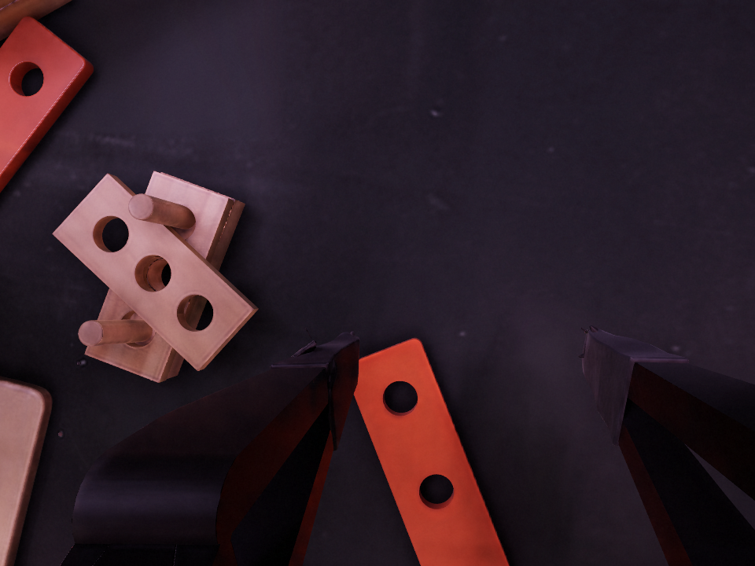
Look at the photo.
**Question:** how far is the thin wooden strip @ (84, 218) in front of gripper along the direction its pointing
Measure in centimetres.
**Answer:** 5.1

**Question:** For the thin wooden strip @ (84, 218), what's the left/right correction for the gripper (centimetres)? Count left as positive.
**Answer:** +12.8

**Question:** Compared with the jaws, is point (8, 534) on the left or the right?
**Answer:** left

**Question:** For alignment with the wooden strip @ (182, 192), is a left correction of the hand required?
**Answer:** yes

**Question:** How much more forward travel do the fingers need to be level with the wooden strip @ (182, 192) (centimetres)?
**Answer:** 5.9

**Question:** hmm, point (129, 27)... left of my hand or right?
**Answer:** left

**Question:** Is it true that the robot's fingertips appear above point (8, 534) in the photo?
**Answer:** yes

